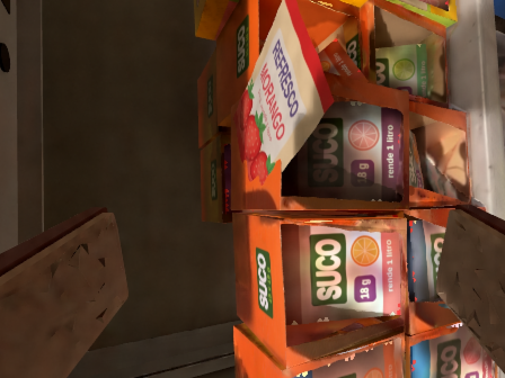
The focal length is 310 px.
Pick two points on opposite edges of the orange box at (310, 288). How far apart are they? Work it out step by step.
Real span: about 13.4 cm
Edges: (235, 290), (405, 287)
Span in the image = sqrt((405 - 235)^2 + (290 - 287)^2) = 170 px
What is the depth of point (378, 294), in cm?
22.5
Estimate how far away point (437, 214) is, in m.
0.247
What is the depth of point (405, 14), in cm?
27.5
